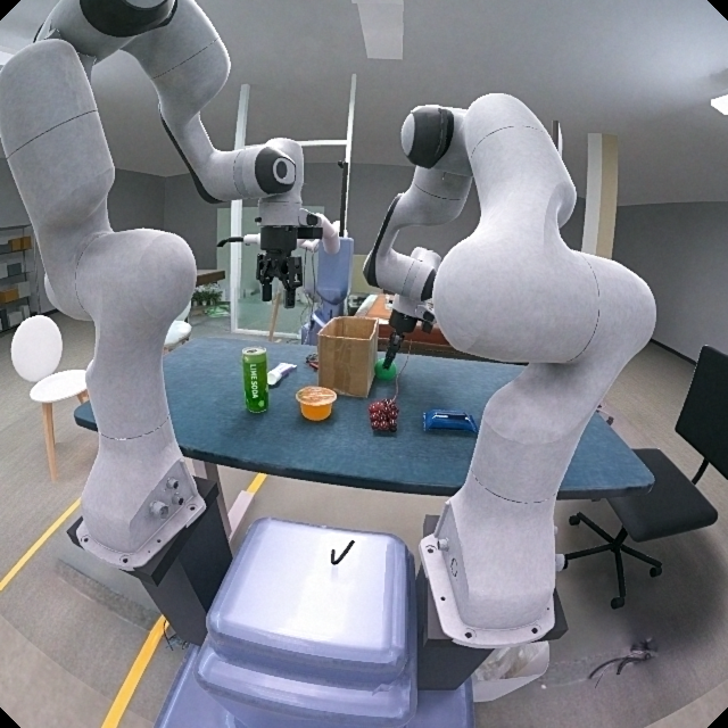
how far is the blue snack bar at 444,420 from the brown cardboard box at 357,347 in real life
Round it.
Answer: 27cm.
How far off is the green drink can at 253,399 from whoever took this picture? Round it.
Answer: 75cm.
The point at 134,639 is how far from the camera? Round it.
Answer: 69cm.
